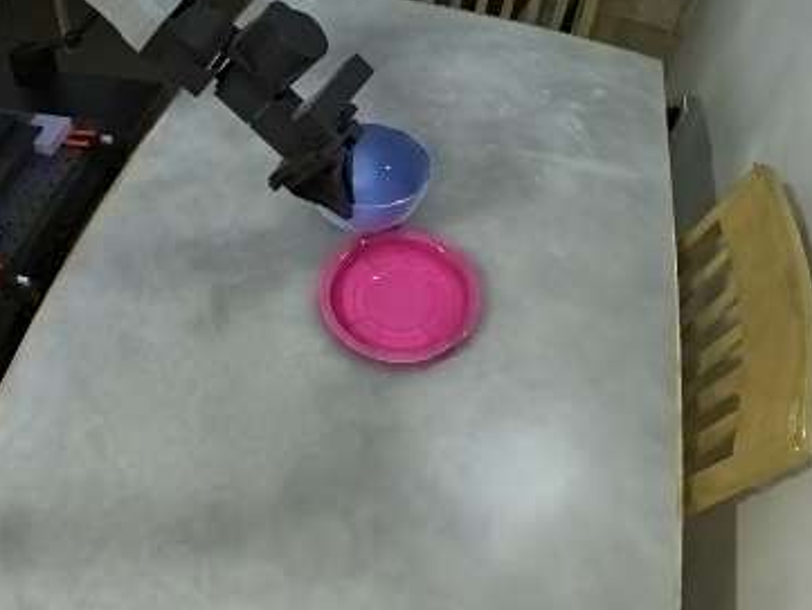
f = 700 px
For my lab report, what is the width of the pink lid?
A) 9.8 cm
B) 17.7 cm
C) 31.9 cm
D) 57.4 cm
B
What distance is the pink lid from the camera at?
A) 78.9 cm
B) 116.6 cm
A
